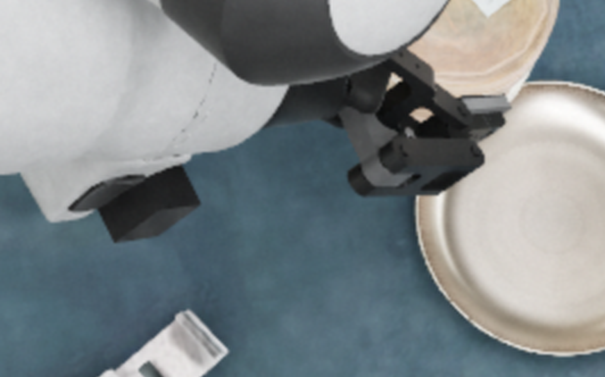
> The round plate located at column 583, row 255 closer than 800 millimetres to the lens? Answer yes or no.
no
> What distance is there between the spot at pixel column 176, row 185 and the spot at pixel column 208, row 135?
I'd say 73 millimetres.
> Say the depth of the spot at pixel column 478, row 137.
The camera is 846 millimetres from the spot at pixel column 478, row 137.
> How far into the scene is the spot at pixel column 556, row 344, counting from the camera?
Close to 997 millimetres.
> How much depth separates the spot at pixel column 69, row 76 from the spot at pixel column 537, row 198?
398 millimetres.
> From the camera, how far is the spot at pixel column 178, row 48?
Looks like 668 millimetres.
